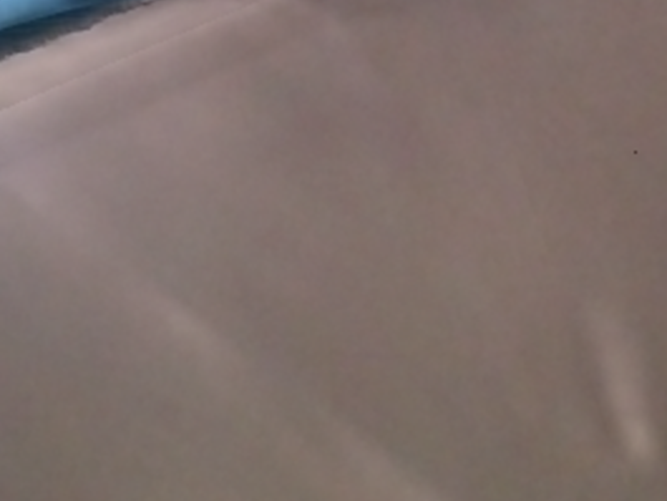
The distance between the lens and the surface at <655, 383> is three hundred eighteen millimetres.
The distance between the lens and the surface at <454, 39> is three hundred eleven millimetres.
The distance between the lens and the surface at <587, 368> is three hundred eighteen millimetres.
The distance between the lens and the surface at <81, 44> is two hundred seventy-eight millimetres.
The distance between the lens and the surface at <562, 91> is three hundred fourteen millimetres.
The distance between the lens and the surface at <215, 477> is two hundred seventy-three millimetres.
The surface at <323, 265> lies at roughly two hundred ninety-four millimetres from the camera.
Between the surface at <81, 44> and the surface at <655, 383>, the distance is seventy-six millimetres.
